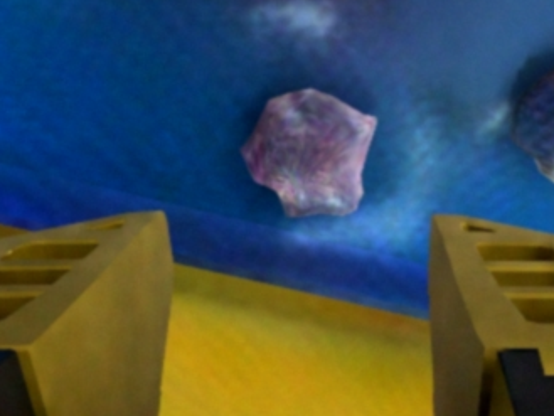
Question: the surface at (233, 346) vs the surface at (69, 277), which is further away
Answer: The surface at (233, 346)

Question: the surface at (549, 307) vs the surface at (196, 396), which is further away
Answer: The surface at (196, 396)

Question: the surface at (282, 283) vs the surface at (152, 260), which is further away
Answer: The surface at (282, 283)

